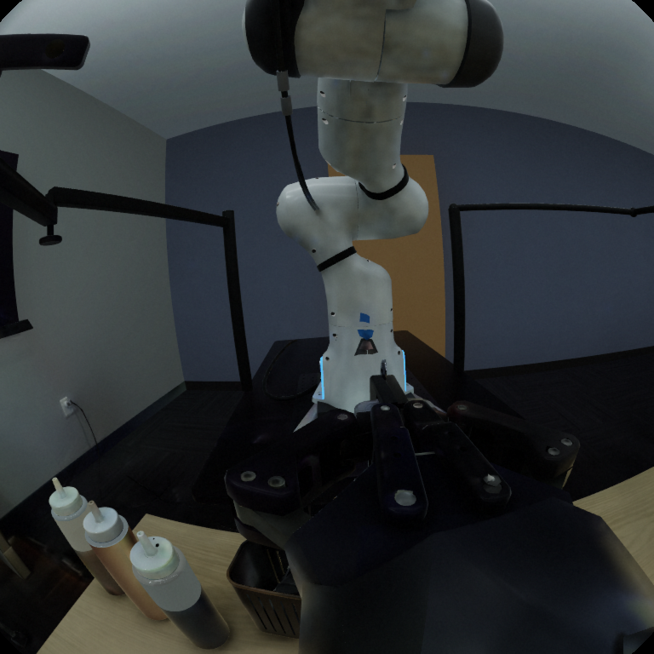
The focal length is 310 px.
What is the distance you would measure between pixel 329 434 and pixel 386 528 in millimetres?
46

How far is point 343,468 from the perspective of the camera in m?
0.117

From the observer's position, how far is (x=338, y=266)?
46.0cm

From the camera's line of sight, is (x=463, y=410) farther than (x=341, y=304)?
No

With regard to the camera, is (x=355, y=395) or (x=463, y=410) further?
(x=355, y=395)

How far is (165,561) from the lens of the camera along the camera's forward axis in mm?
160

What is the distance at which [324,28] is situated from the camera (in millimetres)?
142

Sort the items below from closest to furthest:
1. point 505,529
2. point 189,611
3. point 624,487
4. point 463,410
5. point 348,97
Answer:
point 505,529, point 463,410, point 189,611, point 348,97, point 624,487

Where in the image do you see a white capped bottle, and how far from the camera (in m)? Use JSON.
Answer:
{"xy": [189, 600], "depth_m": 0.162}

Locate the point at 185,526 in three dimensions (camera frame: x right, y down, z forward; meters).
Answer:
(-0.213, 0.300, 0.361)

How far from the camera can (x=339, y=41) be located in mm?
151

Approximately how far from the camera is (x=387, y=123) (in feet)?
0.967

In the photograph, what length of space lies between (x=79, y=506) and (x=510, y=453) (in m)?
0.373

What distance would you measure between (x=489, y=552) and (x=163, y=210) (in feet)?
1.970

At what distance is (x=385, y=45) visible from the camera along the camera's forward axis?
152mm

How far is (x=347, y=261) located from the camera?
45.2cm

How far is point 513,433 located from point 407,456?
0.048 m

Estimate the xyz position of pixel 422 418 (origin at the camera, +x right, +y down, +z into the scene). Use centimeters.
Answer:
(3.7, 3.6, 11.2)
